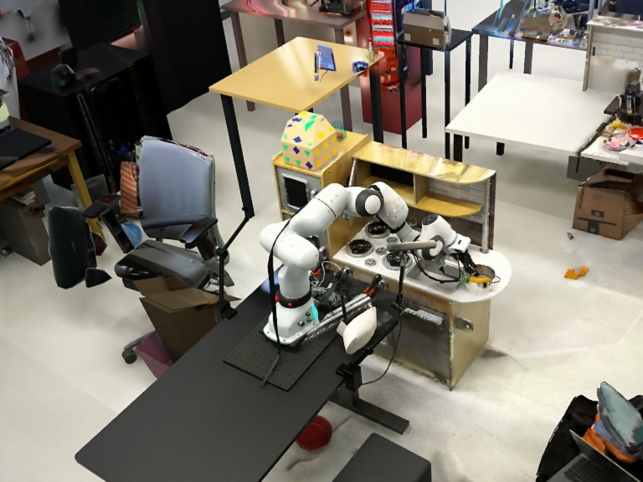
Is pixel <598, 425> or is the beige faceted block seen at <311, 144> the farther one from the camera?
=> The beige faceted block seen at <311, 144>.
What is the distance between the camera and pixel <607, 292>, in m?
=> ~3.79 m.
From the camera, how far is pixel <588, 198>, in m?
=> ~4.07 m.
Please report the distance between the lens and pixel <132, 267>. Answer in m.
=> ~3.52 m.
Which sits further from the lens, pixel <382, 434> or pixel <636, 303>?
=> Pixel <636, 303>.
